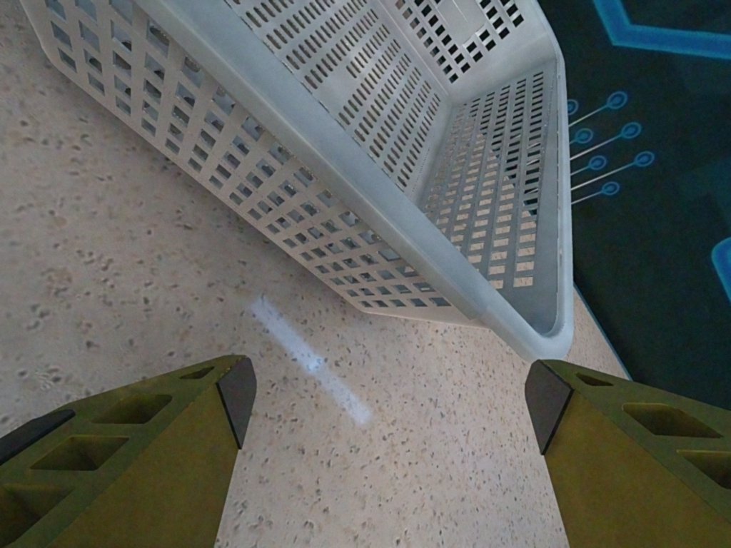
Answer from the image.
Need depth of the white basket at column 545, row 307 from the camera.
Answer:
156 mm
How much more distant than the spot at column 90, row 140 is the spot at column 530, row 430?
Answer:
165 mm
distance the spot at column 530, row 430 and the white basket at column 545, row 307
Answer:
209 mm
Depth estimate for the spot at column 670, row 255, please.
Answer:
434 mm
Does the spot at column 502, row 394 appear closer to the camera than the spot at column 510, row 290 in this picture? Yes or no?
Answer:
no
What's the depth to the spot at column 580, row 404?
Answer:
70 mm
How far does the camera sit from the spot at column 186, row 509?
Answer:
66 mm
